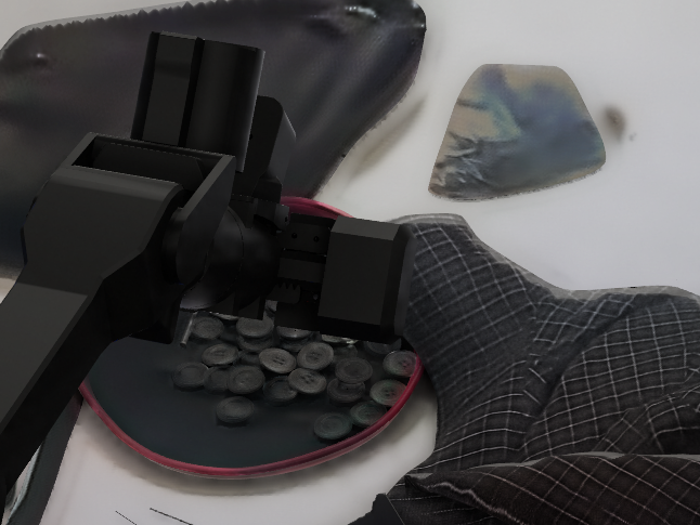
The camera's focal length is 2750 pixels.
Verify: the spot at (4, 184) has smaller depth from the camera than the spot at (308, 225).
no
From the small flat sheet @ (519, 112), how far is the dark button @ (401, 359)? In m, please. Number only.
0.27
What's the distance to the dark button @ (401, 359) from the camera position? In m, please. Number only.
1.80
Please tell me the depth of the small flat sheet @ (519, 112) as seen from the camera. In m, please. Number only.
1.98
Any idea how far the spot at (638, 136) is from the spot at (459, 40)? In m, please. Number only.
0.18
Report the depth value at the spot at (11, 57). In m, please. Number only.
2.01
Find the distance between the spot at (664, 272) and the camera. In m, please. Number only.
1.86
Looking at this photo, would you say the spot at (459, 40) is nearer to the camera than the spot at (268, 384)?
no
